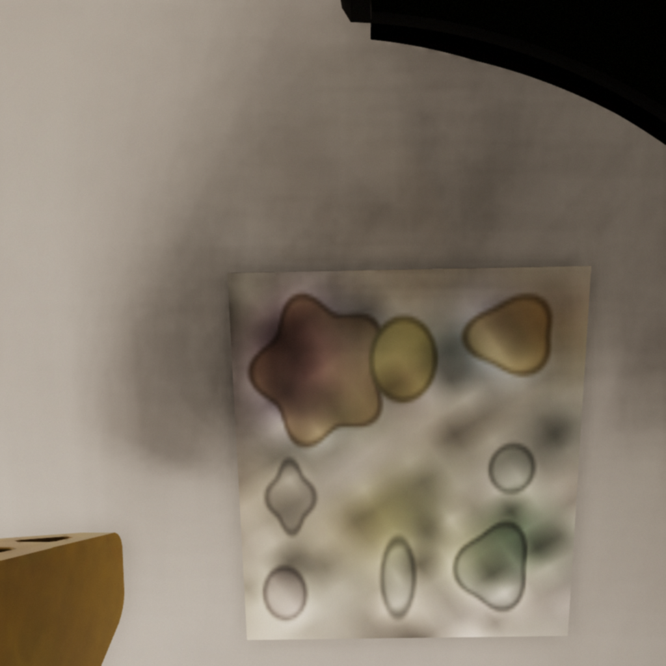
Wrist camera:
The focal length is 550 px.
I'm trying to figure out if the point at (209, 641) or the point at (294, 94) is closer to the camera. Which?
point at (294, 94)
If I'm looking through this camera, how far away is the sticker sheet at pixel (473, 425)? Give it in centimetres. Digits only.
11.1
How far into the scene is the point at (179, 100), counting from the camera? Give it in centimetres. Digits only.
10.2
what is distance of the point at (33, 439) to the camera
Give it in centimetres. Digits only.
11.4
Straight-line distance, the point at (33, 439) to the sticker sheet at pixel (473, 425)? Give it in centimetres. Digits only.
9.0
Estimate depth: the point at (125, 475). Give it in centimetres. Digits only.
11.6
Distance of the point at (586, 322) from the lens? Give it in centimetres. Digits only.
10.7
